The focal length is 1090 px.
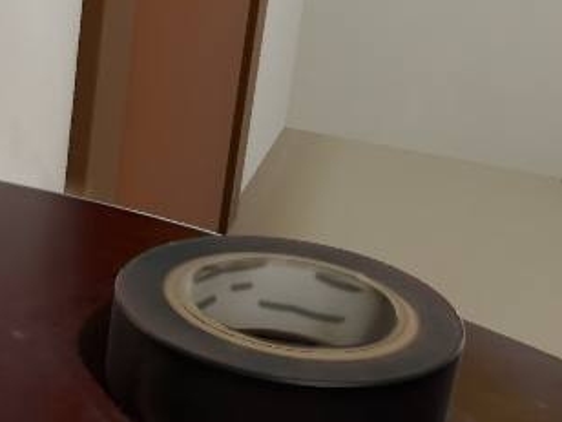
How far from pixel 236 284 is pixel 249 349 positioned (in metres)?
0.04

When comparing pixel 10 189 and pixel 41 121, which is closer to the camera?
pixel 10 189

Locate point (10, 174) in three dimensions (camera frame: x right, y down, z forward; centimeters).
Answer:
(-20.9, -2.8, 85.1)

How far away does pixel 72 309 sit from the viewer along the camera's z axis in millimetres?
220

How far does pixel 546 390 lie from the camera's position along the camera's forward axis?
21.7cm

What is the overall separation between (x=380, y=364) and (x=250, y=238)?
0.06 m

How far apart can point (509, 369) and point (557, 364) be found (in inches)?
0.50

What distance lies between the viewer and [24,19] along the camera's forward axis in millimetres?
817

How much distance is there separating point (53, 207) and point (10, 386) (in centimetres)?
9.1

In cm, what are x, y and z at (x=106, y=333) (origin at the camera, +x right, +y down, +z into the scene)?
(-3.4, 2.4, 21.3)

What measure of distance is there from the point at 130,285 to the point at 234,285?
2.7 centimetres

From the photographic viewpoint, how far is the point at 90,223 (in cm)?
26.7

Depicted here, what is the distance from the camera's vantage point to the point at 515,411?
0.21m

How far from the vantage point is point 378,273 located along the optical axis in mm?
216

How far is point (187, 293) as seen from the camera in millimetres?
193

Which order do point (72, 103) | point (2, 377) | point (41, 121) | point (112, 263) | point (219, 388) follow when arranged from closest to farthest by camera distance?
point (219, 388)
point (2, 377)
point (112, 263)
point (41, 121)
point (72, 103)

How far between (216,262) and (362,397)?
0.160 ft

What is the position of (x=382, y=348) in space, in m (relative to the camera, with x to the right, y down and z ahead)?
(0.017, 0.023, 0.184)

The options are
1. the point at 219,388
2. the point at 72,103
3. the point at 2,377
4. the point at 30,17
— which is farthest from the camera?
the point at 72,103

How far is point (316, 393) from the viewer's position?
0.17m

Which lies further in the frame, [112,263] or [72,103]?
[72,103]

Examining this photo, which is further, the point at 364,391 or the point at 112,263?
the point at 112,263

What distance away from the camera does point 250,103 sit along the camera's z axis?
6.344 feet
